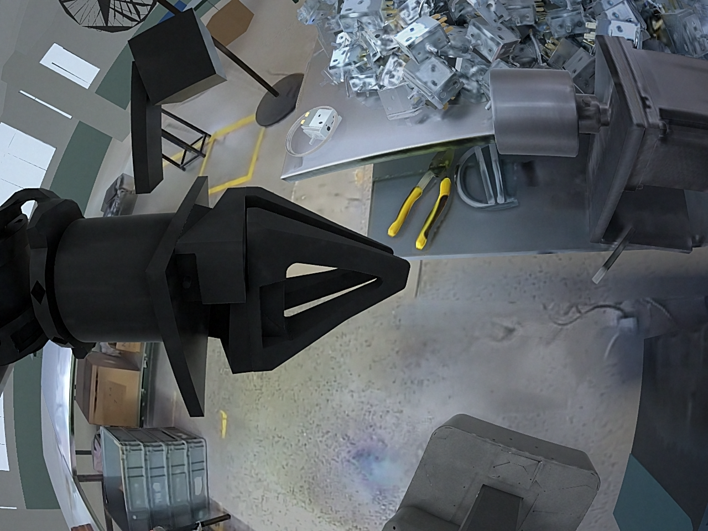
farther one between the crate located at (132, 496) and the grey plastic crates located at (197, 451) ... the grey plastic crates
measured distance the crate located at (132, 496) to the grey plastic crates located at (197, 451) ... 50.1 centimetres
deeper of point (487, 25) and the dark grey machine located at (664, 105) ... point (487, 25)
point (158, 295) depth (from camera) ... 7.6 centimetres
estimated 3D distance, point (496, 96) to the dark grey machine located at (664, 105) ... 11.3 centimetres
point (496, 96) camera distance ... 17.7 centimetres
